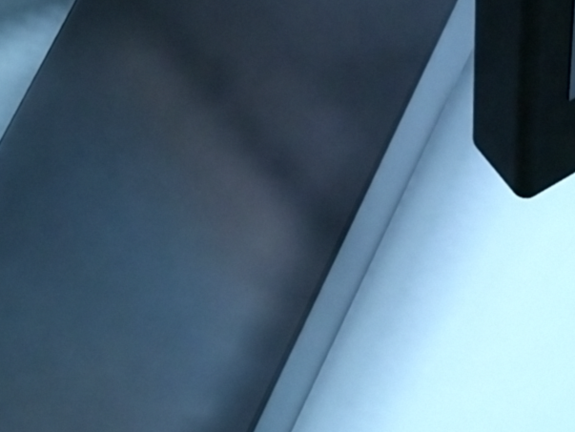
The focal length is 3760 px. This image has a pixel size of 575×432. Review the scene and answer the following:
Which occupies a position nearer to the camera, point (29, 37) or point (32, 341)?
point (32, 341)

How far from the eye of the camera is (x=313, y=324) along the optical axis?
592 mm

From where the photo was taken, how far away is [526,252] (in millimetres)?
616

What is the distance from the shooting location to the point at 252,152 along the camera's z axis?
0.603m

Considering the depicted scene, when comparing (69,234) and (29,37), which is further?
(29,37)

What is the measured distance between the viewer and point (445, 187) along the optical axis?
2.045ft

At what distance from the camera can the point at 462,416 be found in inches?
23.63

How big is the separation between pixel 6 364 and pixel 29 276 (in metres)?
0.016

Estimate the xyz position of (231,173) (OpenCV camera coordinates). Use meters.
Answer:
(-0.009, -0.007, 0.601)

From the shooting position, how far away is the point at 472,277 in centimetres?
61.4

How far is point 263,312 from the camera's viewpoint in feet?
1.928

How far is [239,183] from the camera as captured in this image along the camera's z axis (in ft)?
1.967

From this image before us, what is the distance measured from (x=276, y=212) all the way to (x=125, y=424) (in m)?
0.044

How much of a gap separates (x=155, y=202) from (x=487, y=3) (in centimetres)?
17.0

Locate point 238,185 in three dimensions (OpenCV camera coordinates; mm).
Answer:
(-8, -5, 599)

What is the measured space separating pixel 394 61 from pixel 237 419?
70 millimetres

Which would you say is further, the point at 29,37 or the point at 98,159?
the point at 29,37

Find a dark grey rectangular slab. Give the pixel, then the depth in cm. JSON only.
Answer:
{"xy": [142, 254], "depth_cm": 59.3}
